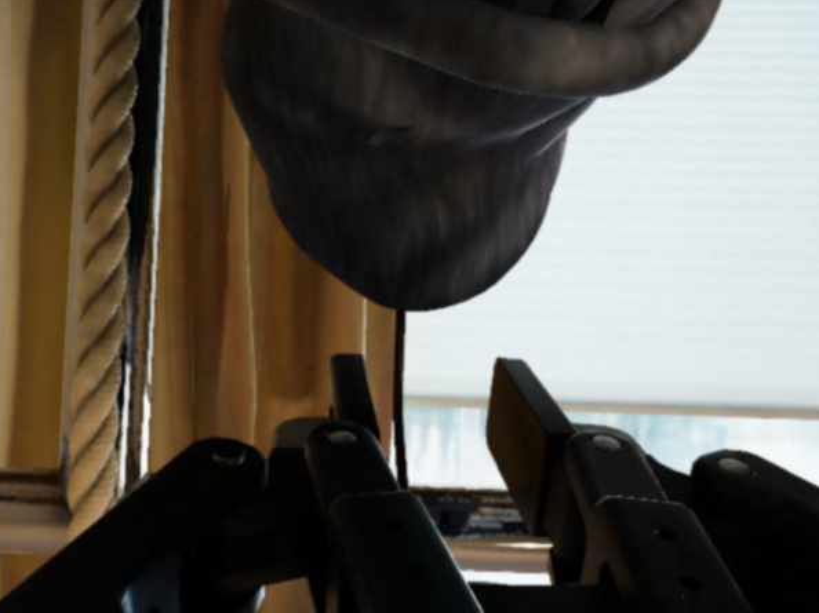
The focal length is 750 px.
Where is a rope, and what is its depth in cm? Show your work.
Location: (113, 43)
Endpoints: (78, 246), (125, 248)
Size in the image = sqrt((125 - 78)**2 + (248 - 246)**2) = 47 px
Real size ~ 1.1 cm
Distance from the camera = focal length * real size / size in the image = 750 * 1.1 / 47 = 17.6 cm
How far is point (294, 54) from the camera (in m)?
0.147
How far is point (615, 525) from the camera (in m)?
0.096
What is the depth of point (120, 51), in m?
0.181
